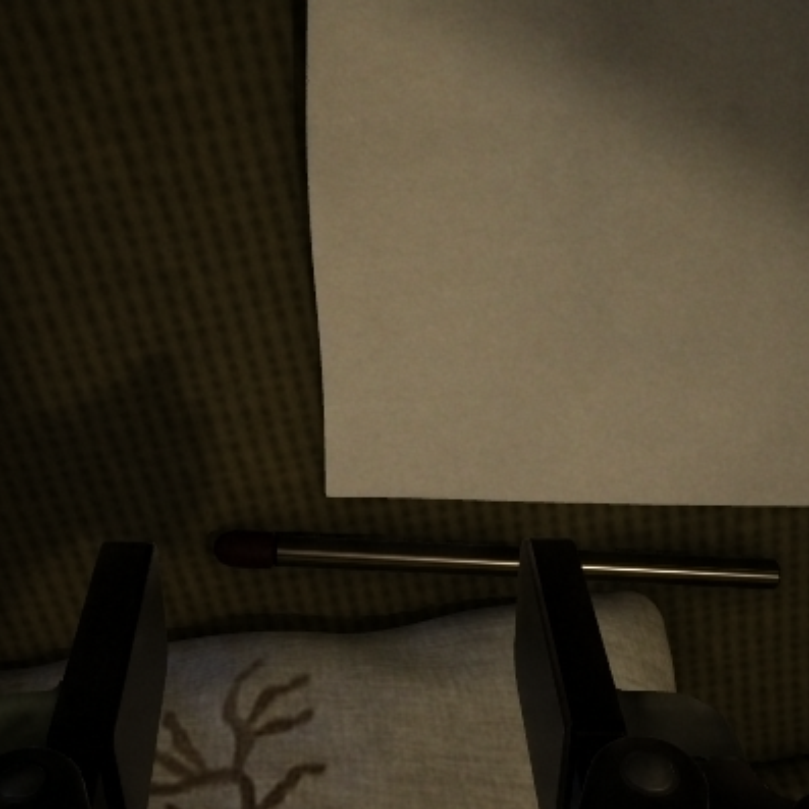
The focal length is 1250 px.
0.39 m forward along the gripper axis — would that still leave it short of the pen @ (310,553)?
No.
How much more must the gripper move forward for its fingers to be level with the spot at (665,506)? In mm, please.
180 mm.
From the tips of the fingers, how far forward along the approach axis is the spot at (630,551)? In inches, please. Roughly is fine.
7 in.
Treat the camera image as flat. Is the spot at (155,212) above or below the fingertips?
Above.
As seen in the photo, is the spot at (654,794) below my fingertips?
Yes.
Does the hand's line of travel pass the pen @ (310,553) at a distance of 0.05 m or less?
No.
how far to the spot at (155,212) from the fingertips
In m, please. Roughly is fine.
0.19 m.
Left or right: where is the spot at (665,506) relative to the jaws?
Right.
